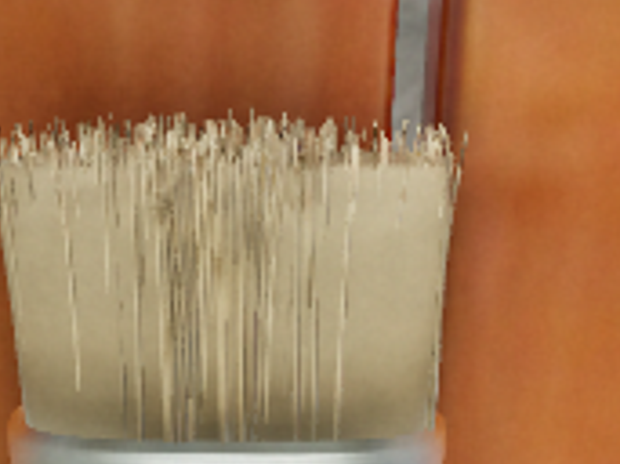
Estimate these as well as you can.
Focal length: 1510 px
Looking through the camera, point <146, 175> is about 11 centimetres away.
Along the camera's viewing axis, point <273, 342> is 12 centimetres out.
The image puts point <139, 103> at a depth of 12 centimetres.
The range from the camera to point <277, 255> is 11 centimetres.
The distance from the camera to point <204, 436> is 12 centimetres.
